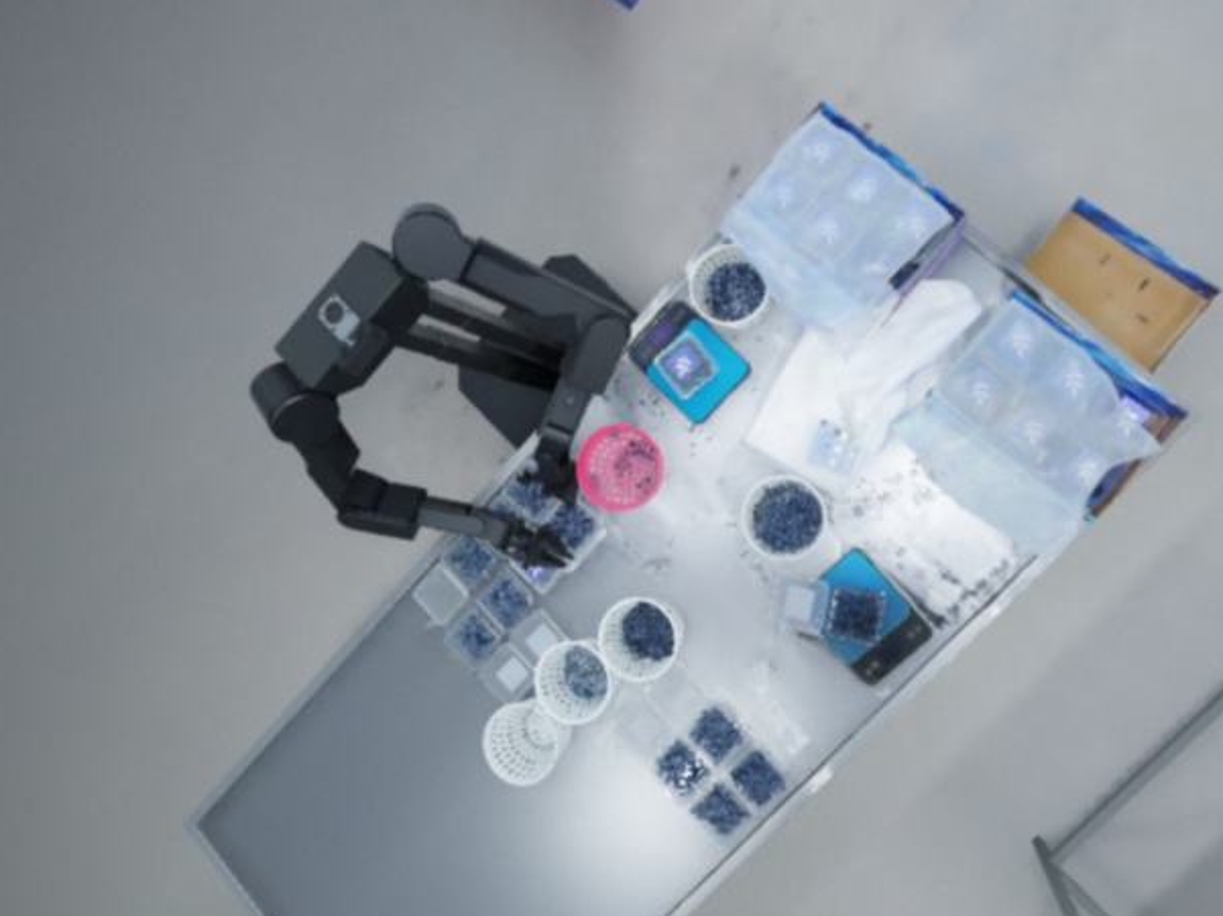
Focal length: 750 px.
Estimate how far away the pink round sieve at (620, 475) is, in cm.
166.4
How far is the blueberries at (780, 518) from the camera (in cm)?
162.1
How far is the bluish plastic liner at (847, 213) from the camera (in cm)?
152.1
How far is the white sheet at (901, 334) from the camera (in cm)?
159.0
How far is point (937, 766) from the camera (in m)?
2.415
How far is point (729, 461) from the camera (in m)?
1.742
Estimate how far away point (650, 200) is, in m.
2.726
